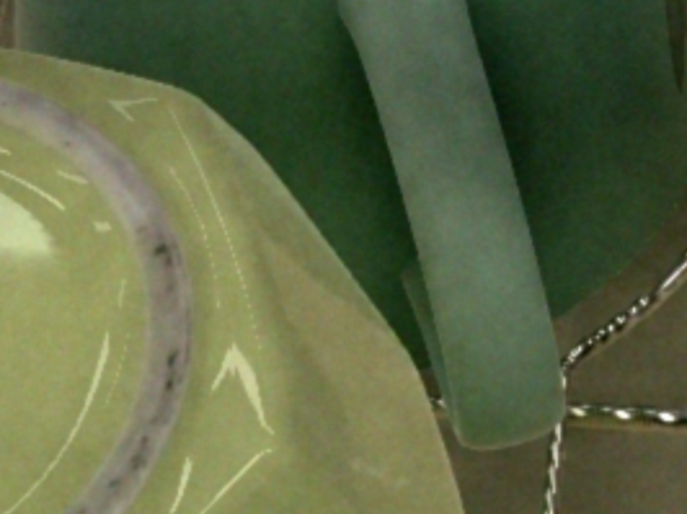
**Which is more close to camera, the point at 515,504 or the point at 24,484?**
The point at 24,484 is the nearer one.

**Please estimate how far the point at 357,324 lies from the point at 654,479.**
About 0.158 metres apart.

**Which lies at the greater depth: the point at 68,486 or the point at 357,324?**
It's the point at 357,324.

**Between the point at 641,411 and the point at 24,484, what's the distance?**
I get 0.139 metres.

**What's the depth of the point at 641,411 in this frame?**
The point at 641,411 sits about 0.302 metres away.

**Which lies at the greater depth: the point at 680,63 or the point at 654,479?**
I think the point at 654,479.

